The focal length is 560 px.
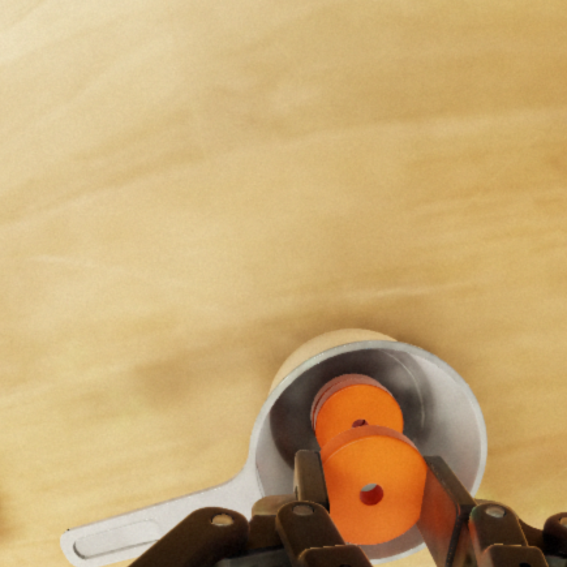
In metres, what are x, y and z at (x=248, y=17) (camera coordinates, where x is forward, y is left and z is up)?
(0.227, 0.013, 0.118)

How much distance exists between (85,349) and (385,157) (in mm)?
156

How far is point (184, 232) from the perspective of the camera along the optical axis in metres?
0.235

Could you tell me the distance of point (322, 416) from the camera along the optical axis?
219 mm

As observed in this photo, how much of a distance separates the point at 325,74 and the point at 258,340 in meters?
0.119

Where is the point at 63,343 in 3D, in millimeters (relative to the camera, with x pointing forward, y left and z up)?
(238, 100, -24)

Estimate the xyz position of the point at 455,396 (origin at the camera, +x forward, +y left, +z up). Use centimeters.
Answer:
(19.9, -6.5, -4.0)

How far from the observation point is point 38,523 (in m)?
0.246

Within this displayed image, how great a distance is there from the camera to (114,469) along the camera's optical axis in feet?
0.799

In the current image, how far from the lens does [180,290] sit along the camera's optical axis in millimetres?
237

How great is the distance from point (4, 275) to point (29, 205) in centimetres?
3.4

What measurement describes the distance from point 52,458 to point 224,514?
16.6cm

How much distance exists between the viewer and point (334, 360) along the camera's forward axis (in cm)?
23.9

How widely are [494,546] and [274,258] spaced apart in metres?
0.160

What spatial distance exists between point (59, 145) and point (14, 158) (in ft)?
0.072

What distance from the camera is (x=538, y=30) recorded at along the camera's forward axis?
0.229 metres

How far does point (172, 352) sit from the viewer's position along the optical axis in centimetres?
23.9

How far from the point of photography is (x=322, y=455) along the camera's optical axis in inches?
6.16
